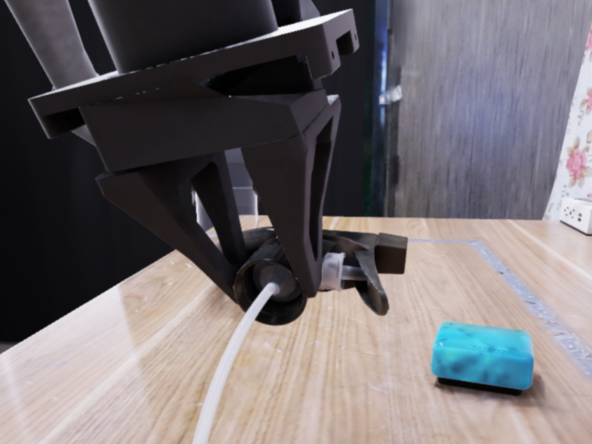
**Question:** Tell me if the small turquoise block near [461, 350] would slide into a 4 centimeters opening without touching the sides. True or false?
**Answer:** false

**Question:** which is nearer, the small turquoise block near [461, 350] or the black spray nozzle near [280, 287]
**Answer:** the black spray nozzle

**Question:** What's the distance between the black spray nozzle near [280, 287] and the small turquoise block near [461, 350]?
**Answer:** ~17.5 centimeters

